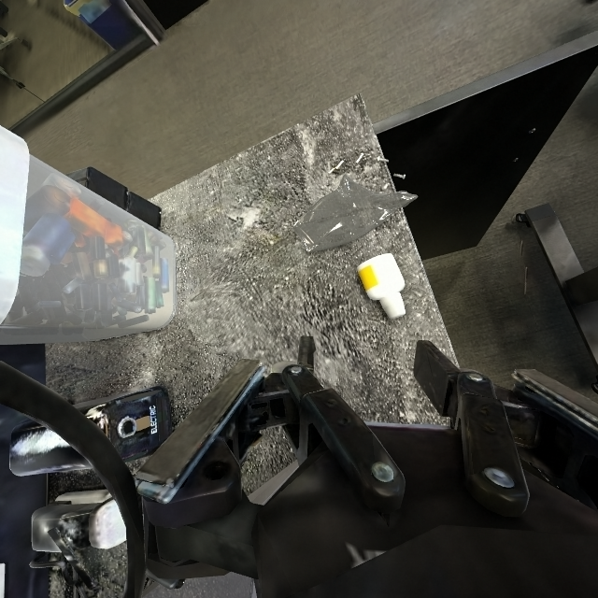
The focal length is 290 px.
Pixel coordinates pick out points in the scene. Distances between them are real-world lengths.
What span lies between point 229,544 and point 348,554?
0.088 feet

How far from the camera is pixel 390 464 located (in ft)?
0.228

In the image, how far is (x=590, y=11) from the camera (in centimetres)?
109.4

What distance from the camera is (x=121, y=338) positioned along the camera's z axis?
0.461 metres

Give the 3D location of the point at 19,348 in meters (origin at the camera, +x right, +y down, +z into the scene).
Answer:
(-0.461, 0.082, 0.483)

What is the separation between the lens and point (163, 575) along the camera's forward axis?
7.0 centimetres

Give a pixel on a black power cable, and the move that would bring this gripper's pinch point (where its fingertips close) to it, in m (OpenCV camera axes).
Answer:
(78, 590), offset (-0.341, 0.371, 0.235)

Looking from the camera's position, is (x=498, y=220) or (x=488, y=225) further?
(x=498, y=220)

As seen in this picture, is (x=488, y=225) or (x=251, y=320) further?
(x=488, y=225)

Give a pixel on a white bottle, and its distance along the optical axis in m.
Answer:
(379,284), 0.314 m

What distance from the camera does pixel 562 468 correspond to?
0.335ft

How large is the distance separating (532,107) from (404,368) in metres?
0.420

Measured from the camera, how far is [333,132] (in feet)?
1.285

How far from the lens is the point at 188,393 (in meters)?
0.403

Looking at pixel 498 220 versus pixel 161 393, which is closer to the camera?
pixel 161 393

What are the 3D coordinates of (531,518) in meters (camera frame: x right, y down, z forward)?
(0.050, 0.048, 0.064)

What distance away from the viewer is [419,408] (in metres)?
0.305

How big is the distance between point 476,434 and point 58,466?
1.419 ft

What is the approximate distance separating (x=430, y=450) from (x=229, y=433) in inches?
2.37
